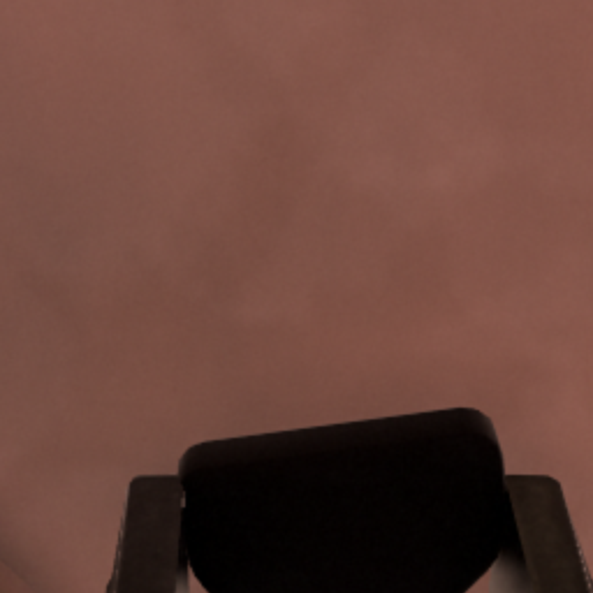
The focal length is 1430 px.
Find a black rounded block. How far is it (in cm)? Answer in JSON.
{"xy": [299, 513], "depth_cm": 17.2}
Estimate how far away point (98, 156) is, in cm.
19.8
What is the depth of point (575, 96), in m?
0.191
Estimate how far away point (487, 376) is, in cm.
20.9
